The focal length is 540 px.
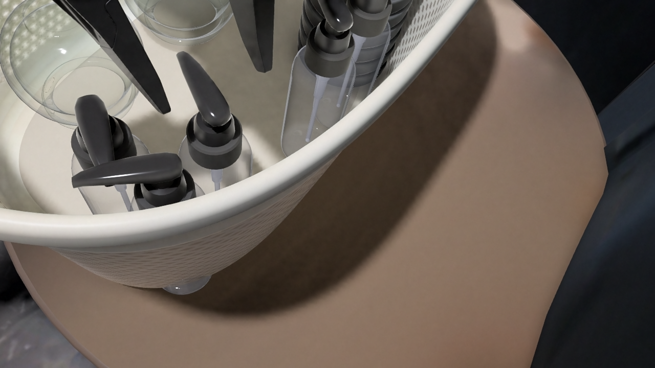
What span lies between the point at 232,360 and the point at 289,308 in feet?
0.156

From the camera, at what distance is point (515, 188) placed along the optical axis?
1.394ft

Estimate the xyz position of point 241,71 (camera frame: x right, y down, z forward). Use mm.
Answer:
(-69, -90, 433)

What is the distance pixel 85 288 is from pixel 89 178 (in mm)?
147

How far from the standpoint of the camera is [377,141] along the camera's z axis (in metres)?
0.425

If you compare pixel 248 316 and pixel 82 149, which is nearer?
pixel 82 149

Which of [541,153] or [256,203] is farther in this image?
[541,153]

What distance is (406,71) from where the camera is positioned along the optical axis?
0.592 feet

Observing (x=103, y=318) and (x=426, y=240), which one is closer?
(x=103, y=318)

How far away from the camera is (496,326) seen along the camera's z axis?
37.2cm

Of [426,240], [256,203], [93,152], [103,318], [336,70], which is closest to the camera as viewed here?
[256,203]

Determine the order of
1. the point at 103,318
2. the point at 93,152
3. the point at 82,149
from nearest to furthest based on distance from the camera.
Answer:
the point at 93,152 → the point at 82,149 → the point at 103,318

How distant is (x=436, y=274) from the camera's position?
382 mm

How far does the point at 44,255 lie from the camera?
13.62 inches

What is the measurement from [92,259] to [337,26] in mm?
165

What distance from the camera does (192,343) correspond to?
336 millimetres

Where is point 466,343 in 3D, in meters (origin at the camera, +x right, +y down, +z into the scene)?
(0.093, 0.107, 0.364)

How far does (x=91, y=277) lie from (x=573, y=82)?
0.424 m

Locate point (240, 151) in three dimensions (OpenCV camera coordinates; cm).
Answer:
(-4.5, -1.7, 27.9)

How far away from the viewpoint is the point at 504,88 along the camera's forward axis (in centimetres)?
47.0

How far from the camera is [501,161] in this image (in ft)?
1.426

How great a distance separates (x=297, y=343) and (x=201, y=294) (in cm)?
6.9

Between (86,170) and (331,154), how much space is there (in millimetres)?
116
